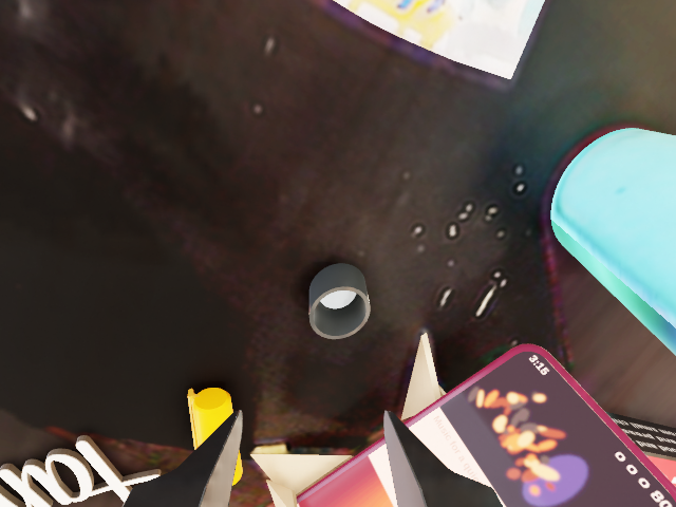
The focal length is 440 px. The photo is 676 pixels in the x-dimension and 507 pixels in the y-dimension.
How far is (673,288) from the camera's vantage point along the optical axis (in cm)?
13.5

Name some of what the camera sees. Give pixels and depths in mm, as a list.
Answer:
- white name letters (82,471): 186 mm
- dark grey hollow cylinder (329,289): 161 mm

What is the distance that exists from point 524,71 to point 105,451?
23.2 cm

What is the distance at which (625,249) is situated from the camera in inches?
5.93

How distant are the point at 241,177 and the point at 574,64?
0.128 metres

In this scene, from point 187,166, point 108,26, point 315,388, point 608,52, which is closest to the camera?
point 108,26

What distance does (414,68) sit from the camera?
0.495 ft

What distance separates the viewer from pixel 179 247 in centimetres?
15.8

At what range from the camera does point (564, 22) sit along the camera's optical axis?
0.157 metres

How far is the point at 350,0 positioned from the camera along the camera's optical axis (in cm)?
13.5

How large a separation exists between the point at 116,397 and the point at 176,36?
143mm

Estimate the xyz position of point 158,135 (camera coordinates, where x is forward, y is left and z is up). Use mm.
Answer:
(139, 59, 39)

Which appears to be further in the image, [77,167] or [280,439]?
[280,439]

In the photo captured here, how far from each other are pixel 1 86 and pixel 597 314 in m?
0.263

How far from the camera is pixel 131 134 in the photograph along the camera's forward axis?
137mm

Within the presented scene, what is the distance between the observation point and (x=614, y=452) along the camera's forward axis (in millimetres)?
160

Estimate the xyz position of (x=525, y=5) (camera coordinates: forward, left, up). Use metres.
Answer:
(0.149, -0.062, 0.082)

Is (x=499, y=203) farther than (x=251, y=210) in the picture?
Yes
